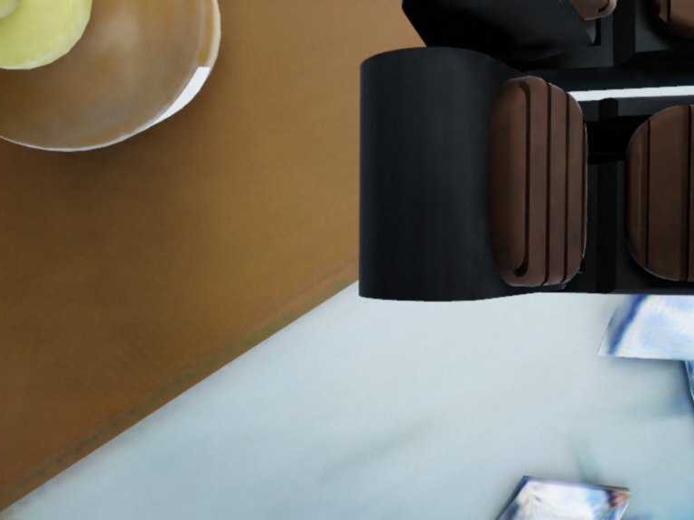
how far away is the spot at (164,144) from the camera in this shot 242 mm.
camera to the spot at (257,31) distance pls 235 mm.
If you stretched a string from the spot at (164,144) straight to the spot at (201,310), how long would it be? 67 mm.
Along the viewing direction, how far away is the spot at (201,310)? 260 mm.
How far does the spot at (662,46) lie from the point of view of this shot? 64 mm.
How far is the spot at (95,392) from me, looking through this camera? 264 mm.
